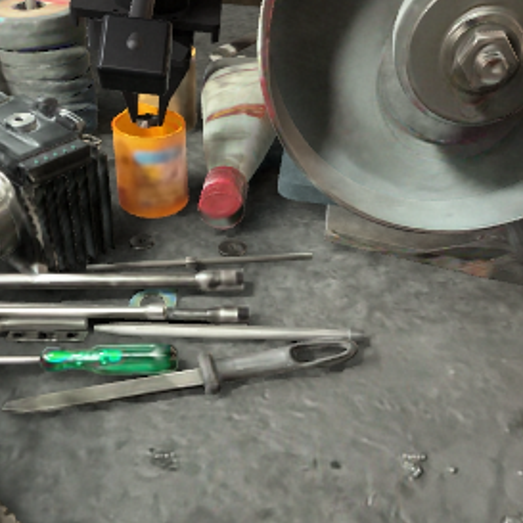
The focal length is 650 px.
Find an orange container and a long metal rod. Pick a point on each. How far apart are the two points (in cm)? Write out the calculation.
Orange container: at (165, 171), depth ≈ 52.7 cm
Long metal rod: at (246, 330), depth ≈ 43.3 cm
Offset in the image plane ≈ 14.1 cm
Depth offset = 52.7 - 43.3 = 9.4 cm
Distance = √(offset in the image plane² + depth offset²) = √(14.1² + 9.4²) = 16.9 cm
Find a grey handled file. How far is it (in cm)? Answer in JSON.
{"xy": [261, 364], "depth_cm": 40.6}
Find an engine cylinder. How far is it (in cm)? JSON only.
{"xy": [50, 181], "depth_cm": 43.5}
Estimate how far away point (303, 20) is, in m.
0.36
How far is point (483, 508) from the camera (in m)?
0.36
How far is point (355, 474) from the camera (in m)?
0.37
